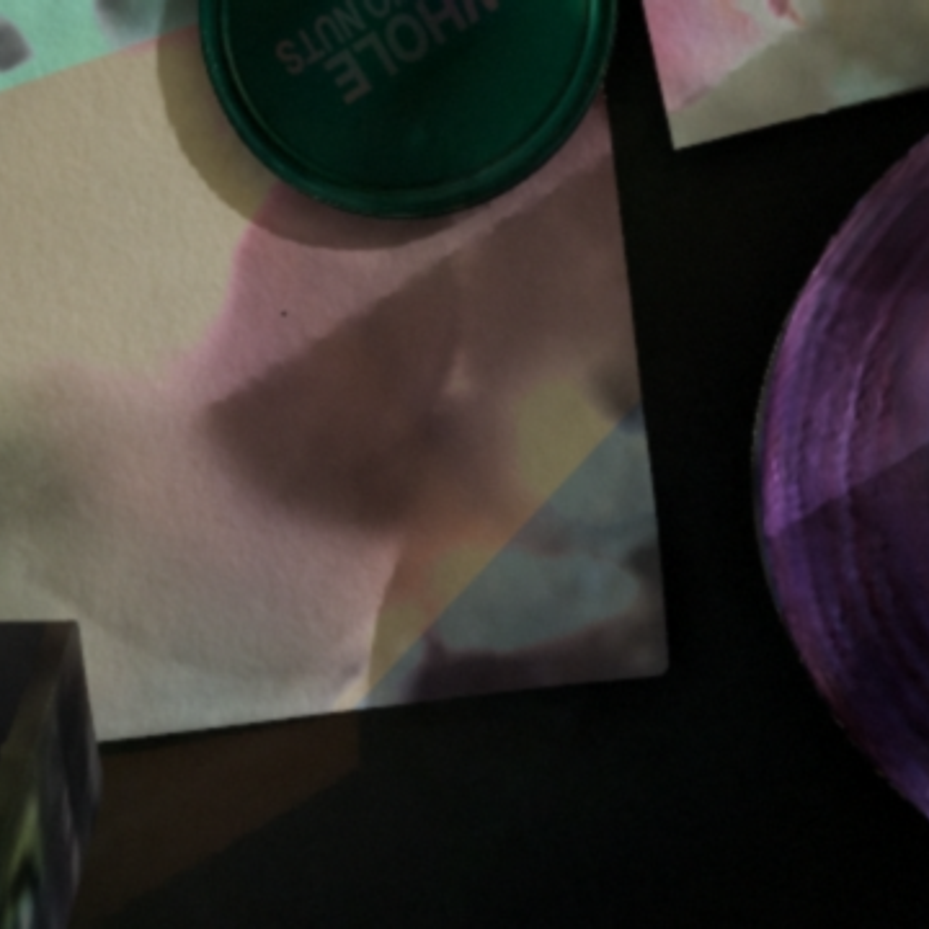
Operator: What is the distance between the camera and the surface at (326, 839)? Report lengths in centimetres. Digits only.
Robot: 37.5
Operator: If the gripper moves 9 cm in the direction it points, is it still short of the surface at (192, 150), or not? (Y/N)
Robot: Y.
Operator: how much do i slide the jaws over and up or down so they're lined up on the surface at (326, 839)
Report lengths in centimetres.
Robot: 4.0 to the left / 16.1 down
